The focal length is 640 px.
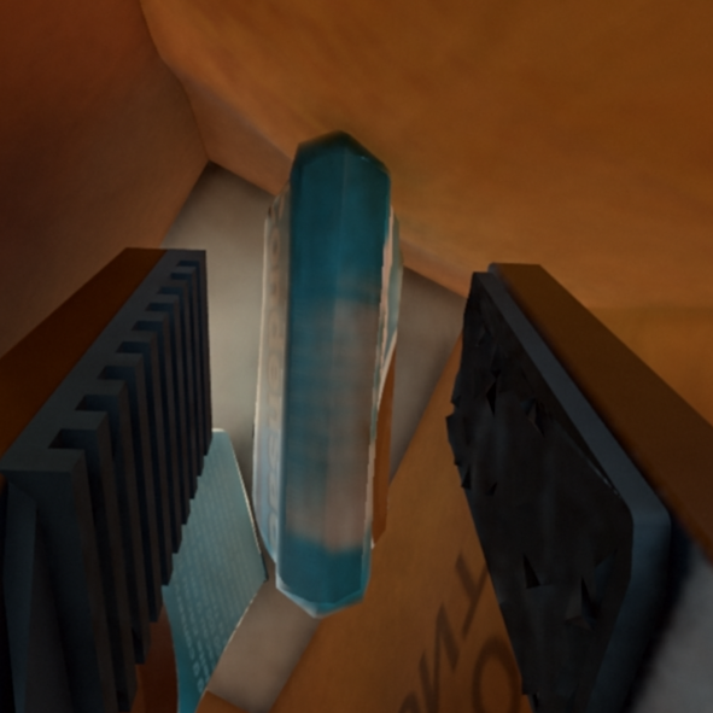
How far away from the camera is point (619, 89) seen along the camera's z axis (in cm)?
5.9

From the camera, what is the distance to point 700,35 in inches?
1.90

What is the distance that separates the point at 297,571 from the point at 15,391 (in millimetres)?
80

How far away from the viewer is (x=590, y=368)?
48 mm

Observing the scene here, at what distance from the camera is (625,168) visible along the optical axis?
0.071 metres

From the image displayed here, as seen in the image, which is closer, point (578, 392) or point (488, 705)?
point (578, 392)

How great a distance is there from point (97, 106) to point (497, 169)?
91mm

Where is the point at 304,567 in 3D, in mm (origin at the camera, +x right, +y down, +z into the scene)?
(-9, 36, 110)

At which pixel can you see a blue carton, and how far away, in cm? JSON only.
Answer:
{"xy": [349, 209], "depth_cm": 9.8}

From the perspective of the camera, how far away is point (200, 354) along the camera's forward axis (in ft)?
0.229

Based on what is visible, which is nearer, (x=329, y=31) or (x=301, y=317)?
(x=329, y=31)

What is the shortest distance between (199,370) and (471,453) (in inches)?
1.18

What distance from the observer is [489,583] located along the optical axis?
151 millimetres

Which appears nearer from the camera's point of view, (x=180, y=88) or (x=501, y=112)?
(x=501, y=112)

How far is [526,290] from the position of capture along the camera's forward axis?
63 millimetres

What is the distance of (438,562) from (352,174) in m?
0.127

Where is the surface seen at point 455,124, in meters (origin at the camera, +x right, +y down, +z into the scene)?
(0.012, -0.029, 0.080)

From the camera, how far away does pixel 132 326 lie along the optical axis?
0.050m
